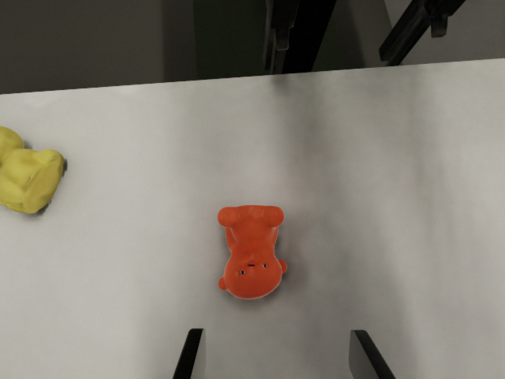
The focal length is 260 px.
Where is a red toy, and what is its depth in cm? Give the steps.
Pixel: (263, 268)
Edges: (251, 205), (253, 299)
Span in the image = sqrt((253 - 251)^2 + (299 - 205)^2) = 94 px
True span: about 7.9 cm
Depth = focal length * true span / span in the image = 260 * 7.9 / 94 = 21.9 cm
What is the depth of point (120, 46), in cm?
120.8
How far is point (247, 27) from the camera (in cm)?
98.8
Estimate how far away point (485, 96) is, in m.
0.307
